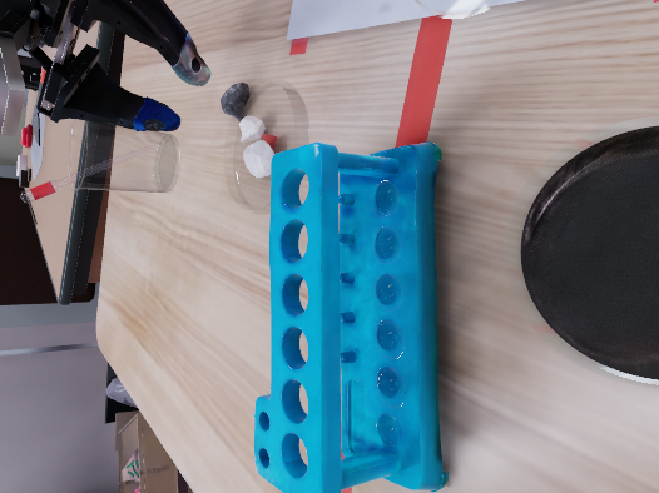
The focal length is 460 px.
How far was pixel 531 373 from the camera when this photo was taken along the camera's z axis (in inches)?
7.81

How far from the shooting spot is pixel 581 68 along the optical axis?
0.617 ft

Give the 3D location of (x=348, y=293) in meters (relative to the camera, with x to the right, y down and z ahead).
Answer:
(0.010, 0.025, 0.253)

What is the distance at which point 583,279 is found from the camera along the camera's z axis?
18.2cm

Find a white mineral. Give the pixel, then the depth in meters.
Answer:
(258, 165), 0.328 meters

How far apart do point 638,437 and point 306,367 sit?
0.118m

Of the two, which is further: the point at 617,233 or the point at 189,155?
the point at 189,155

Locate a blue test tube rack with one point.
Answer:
(382, 277)

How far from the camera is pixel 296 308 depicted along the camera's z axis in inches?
8.02

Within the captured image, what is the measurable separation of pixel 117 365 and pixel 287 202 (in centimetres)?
51.2

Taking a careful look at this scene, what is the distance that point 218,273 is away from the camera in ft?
1.309

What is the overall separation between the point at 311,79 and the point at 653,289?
0.227m

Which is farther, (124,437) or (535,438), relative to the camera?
(124,437)

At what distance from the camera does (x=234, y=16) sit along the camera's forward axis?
1.287ft

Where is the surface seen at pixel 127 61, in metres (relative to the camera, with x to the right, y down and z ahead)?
(-0.278, -0.253, 0.612)

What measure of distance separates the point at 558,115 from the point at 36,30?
30.4 centimetres

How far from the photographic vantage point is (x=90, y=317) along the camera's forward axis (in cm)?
195.2

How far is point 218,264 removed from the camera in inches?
15.73

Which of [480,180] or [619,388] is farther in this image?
[480,180]
